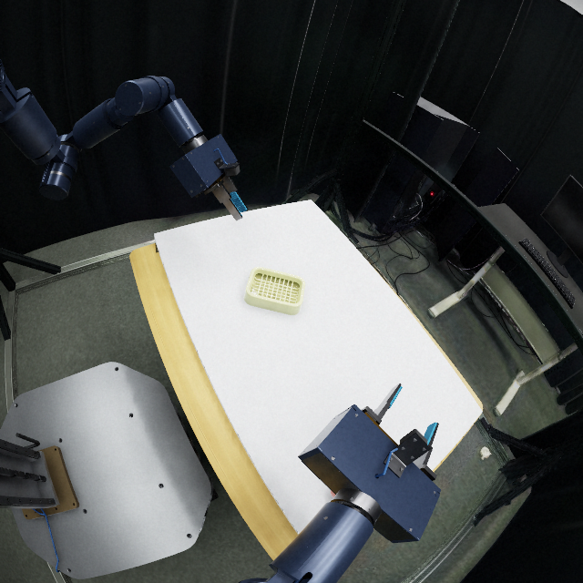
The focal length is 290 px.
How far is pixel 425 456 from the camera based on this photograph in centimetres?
28.1

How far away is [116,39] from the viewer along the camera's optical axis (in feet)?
2.430

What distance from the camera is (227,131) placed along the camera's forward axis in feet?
4.660

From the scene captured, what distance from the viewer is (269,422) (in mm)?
461

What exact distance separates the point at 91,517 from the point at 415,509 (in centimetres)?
71.1

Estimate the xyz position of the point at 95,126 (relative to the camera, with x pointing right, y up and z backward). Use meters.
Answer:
(-0.380, 0.320, -0.396)

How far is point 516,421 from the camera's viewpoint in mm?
1246

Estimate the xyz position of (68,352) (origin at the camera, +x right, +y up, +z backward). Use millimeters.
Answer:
(-1011, -275, -1003)

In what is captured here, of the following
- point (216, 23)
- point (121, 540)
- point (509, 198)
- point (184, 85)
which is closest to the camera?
point (121, 540)

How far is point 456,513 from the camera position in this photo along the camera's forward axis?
2.930 feet

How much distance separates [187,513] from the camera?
493mm

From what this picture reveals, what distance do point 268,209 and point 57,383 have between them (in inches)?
31.69

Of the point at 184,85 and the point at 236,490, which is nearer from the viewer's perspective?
the point at 236,490

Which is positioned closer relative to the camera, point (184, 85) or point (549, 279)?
point (549, 279)

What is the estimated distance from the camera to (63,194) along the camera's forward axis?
1.499ft

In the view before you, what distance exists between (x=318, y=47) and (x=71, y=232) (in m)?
1.768

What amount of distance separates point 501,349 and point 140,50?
8.821 ft

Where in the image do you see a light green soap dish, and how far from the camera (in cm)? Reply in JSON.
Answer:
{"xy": [259, 303], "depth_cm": 59.4}
